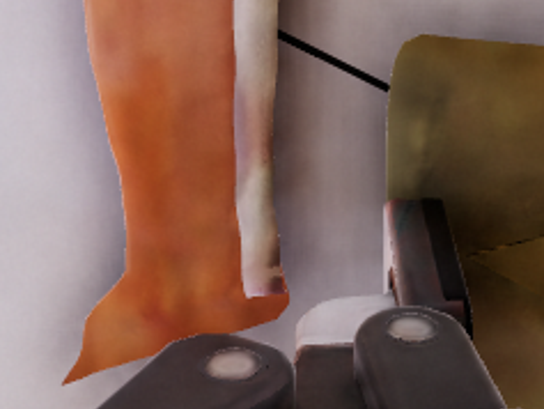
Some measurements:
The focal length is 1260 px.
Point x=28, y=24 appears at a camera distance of 7.0 inches.
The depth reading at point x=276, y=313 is 7.3 inches.
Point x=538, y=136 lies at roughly 6.2 inches from the camera.
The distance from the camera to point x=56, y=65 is 7.1 inches.
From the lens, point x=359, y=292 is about 7.7 inches away.
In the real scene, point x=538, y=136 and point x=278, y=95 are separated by 1.6 inches, point to point.
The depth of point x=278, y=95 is 7.2 inches.
